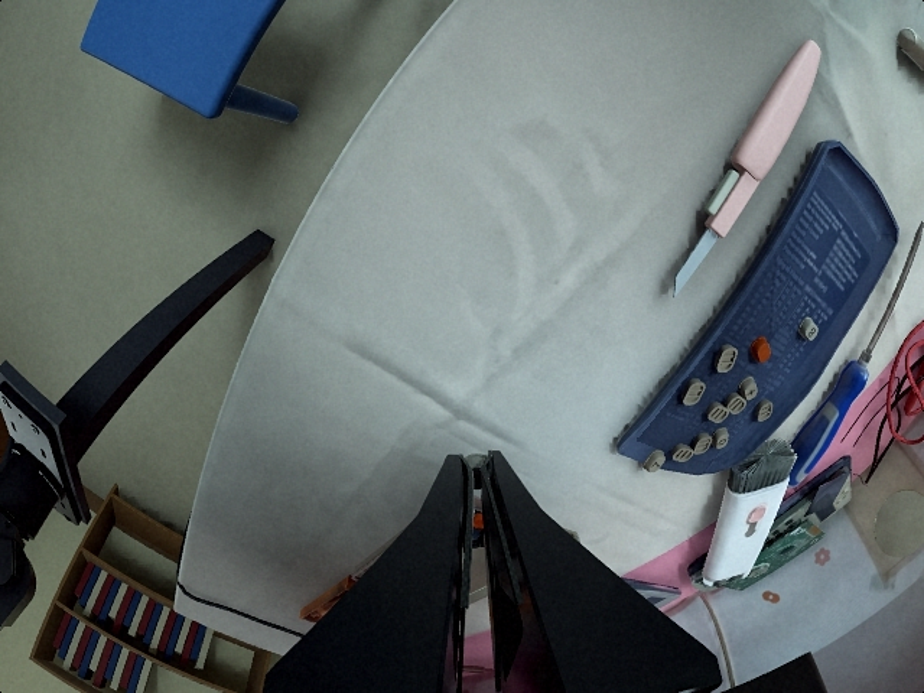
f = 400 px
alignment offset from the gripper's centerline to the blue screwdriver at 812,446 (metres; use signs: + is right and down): +0.19, +0.04
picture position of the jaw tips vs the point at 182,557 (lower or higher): higher
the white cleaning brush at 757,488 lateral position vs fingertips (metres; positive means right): +0.15
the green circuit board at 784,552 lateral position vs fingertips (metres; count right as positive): +0.25
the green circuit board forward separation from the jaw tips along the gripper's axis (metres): 0.04
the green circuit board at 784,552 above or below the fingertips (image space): below
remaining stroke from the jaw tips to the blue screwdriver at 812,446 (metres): 0.03
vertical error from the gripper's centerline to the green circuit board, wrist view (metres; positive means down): +0.16
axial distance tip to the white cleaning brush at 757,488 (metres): 0.03
